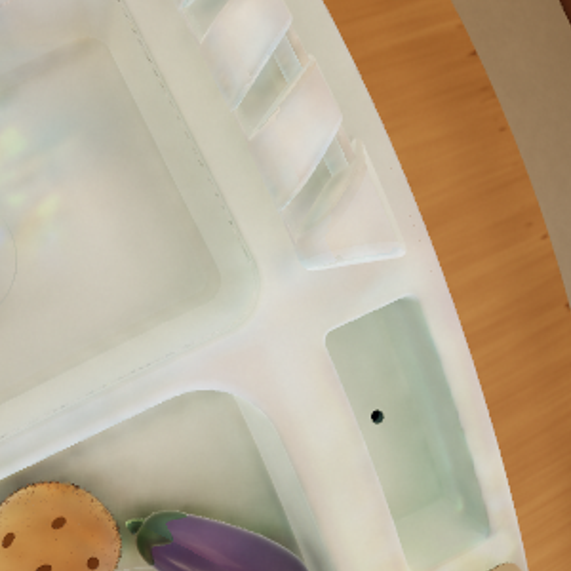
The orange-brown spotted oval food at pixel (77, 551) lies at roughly 190 mm from the camera.
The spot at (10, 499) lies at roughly 197 mm from the camera.
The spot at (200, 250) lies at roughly 225 mm from the camera.
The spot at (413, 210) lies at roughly 187 mm from the camera.
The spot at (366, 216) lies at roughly 164 mm from the camera.
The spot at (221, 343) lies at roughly 175 mm from the camera.
